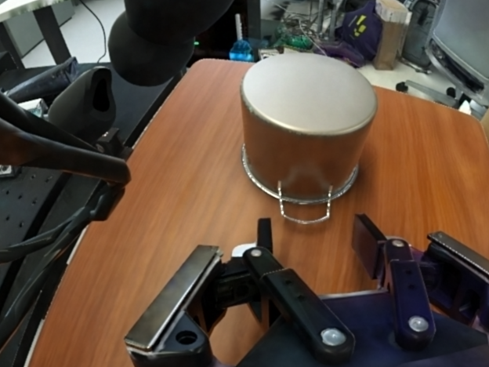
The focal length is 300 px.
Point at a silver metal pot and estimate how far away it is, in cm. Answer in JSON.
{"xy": [291, 154], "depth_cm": 17.3}
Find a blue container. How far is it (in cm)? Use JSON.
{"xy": [240, 52], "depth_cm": 135.5}
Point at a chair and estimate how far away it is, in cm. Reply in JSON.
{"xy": [487, 39], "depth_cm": 74.6}
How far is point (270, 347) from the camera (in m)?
0.078
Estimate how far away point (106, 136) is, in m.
0.221
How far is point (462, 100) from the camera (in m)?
1.209
